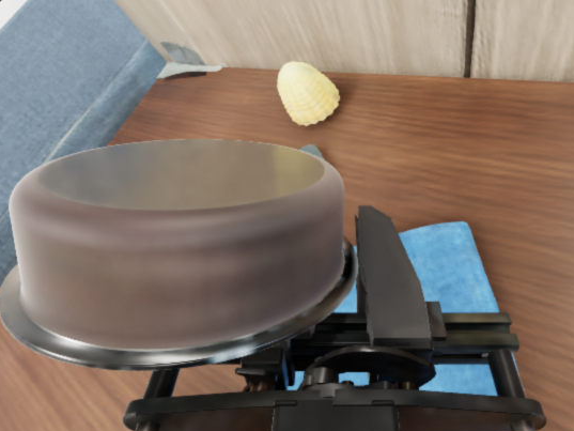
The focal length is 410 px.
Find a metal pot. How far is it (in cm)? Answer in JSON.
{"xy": [119, 241], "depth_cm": 8.1}
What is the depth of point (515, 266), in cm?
17.6
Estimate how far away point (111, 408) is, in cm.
23.2
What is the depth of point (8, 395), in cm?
27.5
